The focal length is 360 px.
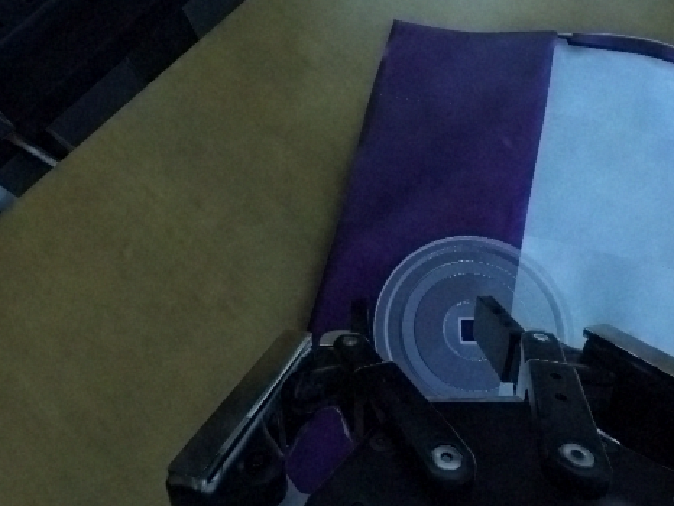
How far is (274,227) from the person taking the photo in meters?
0.211

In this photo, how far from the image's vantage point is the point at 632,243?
0.183 metres

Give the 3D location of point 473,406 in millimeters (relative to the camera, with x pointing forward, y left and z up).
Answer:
(88, -36, -40)

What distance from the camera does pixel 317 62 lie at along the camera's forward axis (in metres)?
0.241

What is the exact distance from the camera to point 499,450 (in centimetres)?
7.5

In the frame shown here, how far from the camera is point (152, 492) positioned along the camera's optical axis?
17.7cm

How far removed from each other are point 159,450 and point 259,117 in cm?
19.7

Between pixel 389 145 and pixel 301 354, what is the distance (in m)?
0.146

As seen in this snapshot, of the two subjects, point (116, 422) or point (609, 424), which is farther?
point (116, 422)

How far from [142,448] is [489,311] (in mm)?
185

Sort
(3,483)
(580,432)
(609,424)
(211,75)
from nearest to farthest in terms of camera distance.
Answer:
(580,432) < (609,424) < (3,483) < (211,75)

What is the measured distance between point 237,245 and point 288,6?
16.9 centimetres

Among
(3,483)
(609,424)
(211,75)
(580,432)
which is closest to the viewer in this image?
(580,432)

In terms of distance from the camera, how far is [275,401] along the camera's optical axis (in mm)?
98

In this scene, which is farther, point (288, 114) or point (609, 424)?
point (288, 114)

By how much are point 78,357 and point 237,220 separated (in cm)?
11.4

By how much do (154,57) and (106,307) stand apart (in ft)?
0.965

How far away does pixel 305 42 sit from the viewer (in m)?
0.246

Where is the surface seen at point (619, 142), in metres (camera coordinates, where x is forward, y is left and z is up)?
(0.195, -0.158, 0.060)

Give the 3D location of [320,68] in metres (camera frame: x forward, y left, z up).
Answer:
(0.239, 0.009, 0.116)

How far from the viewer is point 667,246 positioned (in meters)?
0.182

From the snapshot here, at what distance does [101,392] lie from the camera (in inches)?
7.61

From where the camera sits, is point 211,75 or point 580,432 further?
point 211,75
